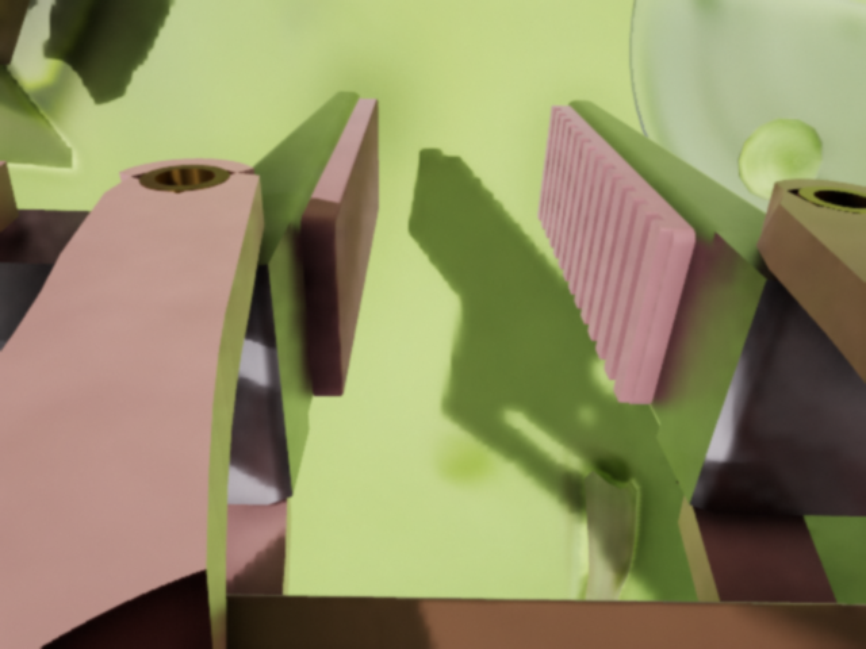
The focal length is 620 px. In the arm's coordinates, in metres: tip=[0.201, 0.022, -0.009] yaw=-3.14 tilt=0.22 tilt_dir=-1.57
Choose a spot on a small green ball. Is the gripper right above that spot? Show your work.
Small green ball: at (794, 141)
Going straight down, the gripper lands at: (454, 154)
Error right in the image ≈ 0.066 m
Error up in the image ≈ 0.005 m
Image right, in the arm's axes = (cos(yaw), sin(yaw)) = (cos(-3.14), sin(-3.14)) = (-1.000, -0.002)
Image up, in the arm's axes = (-sin(yaw), cos(yaw)) = (0.002, -1.000)
Move = error right × image right + error up × image up = 0.066 × (-1.000, -0.002) + 0.005 × (0.002, -1.000) = (-0.066, -0.005) m
Goal = tip + move = (0.201, 0.022) + (-0.066, -0.005) = (0.135, 0.017) m
Length of the move = √((-0.066)² + (-0.005)²) = 0.066 m
Lined up (within 0.02 m)? 0.066 ≥ 0.02, so no
